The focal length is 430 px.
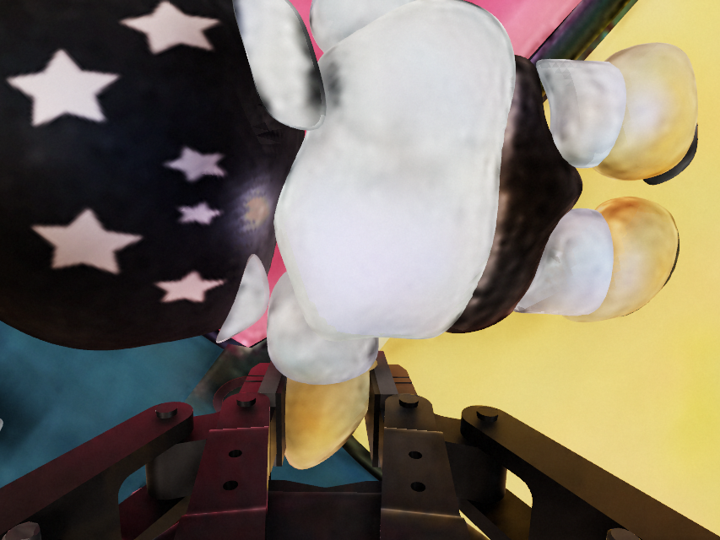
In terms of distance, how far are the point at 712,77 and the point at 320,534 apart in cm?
23.7

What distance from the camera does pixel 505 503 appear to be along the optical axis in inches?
4.18

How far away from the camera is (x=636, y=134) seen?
11.1cm

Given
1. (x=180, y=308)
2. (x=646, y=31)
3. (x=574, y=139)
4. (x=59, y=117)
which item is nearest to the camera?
(x=59, y=117)

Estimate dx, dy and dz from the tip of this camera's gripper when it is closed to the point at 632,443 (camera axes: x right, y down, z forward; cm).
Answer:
(14.6, 4.7, 7.4)

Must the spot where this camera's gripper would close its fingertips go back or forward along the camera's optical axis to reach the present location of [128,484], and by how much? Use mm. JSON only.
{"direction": "forward", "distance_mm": 63}

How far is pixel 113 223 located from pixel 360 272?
0.050 m

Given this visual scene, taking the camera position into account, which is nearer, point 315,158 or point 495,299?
point 315,158

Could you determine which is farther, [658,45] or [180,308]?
[658,45]

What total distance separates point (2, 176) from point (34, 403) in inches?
7.58

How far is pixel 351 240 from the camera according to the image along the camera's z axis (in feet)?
0.310

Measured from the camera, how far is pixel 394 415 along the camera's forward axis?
0.348 ft

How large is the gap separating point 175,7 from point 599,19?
0.183 metres

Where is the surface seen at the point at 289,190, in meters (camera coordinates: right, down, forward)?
(-0.017, -0.019, 0.101)

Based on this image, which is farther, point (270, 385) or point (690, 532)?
point (270, 385)

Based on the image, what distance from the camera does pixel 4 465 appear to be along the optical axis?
206 mm

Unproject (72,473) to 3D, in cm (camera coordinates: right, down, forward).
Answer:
(-5.5, 3.9, 7.9)

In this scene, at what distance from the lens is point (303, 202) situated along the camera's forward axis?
9.7cm

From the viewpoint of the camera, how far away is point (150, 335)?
0.087 metres

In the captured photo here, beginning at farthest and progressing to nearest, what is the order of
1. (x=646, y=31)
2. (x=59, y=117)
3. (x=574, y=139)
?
(x=646, y=31) > (x=574, y=139) > (x=59, y=117)

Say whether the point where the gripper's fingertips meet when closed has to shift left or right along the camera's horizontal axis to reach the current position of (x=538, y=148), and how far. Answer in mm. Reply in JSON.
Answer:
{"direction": "right", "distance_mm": 56}

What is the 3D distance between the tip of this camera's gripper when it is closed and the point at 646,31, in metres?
0.195

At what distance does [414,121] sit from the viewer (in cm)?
9.2

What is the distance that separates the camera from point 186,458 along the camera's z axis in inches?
3.95

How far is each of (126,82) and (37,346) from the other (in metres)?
0.186

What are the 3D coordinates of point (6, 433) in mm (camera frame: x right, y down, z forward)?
(-174, 80, 204)

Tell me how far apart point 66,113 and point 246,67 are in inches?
1.36
